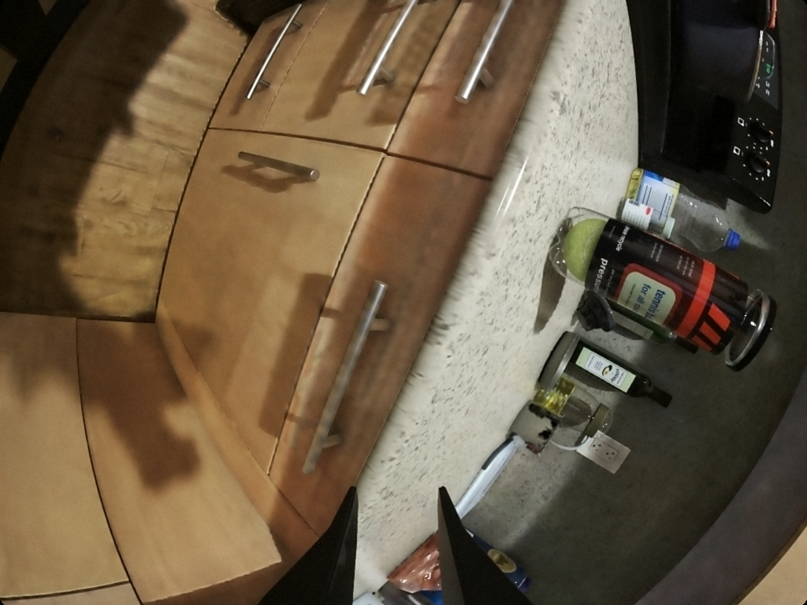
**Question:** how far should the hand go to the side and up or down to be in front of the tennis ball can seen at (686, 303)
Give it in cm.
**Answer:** right 23.2 cm; up 7.2 cm

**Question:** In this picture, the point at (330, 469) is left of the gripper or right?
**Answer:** left

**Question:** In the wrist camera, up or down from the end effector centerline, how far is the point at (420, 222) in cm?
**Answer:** up 12.8 cm

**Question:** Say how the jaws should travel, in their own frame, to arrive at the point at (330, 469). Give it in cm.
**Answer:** left 7.3 cm; down 11.5 cm; forward 16.9 cm

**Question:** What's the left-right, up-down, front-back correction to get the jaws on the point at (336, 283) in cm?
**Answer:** left 6.3 cm; up 7.2 cm; forward 21.0 cm

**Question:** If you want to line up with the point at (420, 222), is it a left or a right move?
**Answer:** right

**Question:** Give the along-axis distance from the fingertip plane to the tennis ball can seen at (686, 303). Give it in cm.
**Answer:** 9.0 cm

